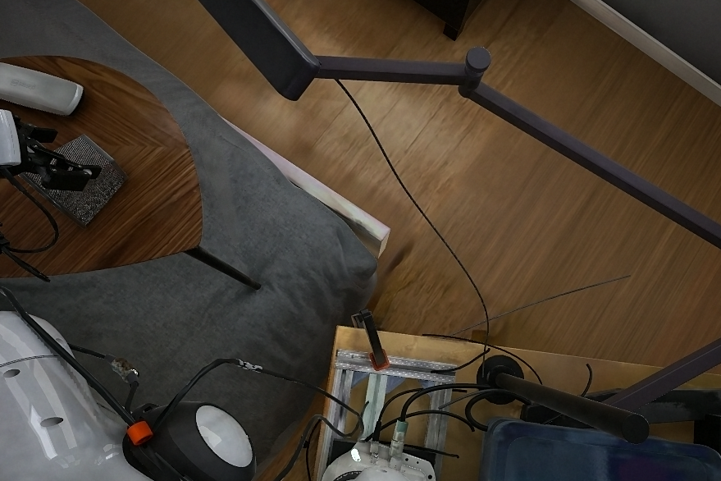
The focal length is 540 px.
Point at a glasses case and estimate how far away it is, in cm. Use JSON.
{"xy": [27, 87], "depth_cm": 89.1}
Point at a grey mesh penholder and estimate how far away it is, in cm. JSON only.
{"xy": [122, 173], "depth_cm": 88.0}
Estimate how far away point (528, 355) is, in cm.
116.4
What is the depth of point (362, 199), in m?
1.947
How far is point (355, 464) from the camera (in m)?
0.964
